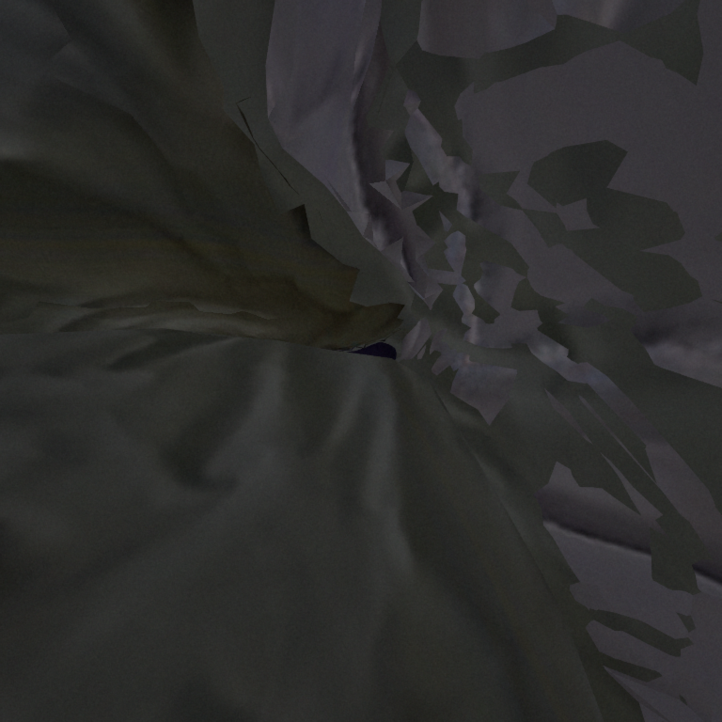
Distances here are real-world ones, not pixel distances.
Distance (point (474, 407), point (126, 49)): 18.4 cm
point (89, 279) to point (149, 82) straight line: 9.0 cm
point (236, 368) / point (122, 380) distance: 4.2 cm
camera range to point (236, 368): 11.3 cm
